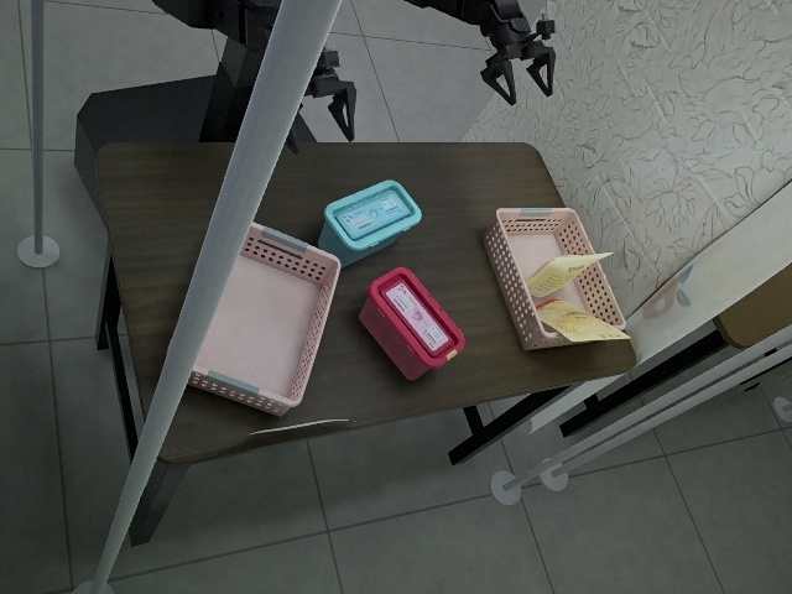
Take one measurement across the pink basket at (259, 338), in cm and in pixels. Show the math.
True size ≈ 28.9 cm
Edge pixels: (240, 402), (303, 242)
Size in the image = √((303 - 240)² + (402 - 242)²) = 172 px
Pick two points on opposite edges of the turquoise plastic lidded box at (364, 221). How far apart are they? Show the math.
True size ≈ 19.6 cm
Edge pixels: (318, 244), (412, 199)
Size in the image = √((412 - 318)² + (244 - 199)²) = 104 px
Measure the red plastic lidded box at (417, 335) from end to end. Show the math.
True size ≈ 18.3 cm
Edge pixels: (374, 280), (441, 365)
Size in the image = √((441 - 374)² + (365 - 280)²) = 108 px
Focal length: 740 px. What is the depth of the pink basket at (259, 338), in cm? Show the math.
Depth = focal length × true size / size in the image = 740 × 28.9 / 172 = 124.3 cm
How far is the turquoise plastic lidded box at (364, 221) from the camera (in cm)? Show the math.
Depth = focal length × true size / size in the image = 740 × 19.6 / 104 = 139.5 cm
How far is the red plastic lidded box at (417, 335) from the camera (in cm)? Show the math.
Depth = focal length × true size / size in the image = 740 × 18.3 / 108 = 125.4 cm
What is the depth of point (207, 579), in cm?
172.2
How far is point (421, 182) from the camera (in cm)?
156.8
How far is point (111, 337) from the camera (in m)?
1.728
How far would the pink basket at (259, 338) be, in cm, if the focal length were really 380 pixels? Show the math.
Depth = focal length × true size / size in the image = 380 × 28.9 / 172 = 63.8 cm
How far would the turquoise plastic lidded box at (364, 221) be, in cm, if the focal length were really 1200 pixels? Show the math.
Depth = focal length × true size / size in the image = 1200 × 19.6 / 104 = 226.2 cm
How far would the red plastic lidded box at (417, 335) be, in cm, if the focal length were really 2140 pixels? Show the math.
Depth = focal length × true size / size in the image = 2140 × 18.3 / 108 = 362.6 cm
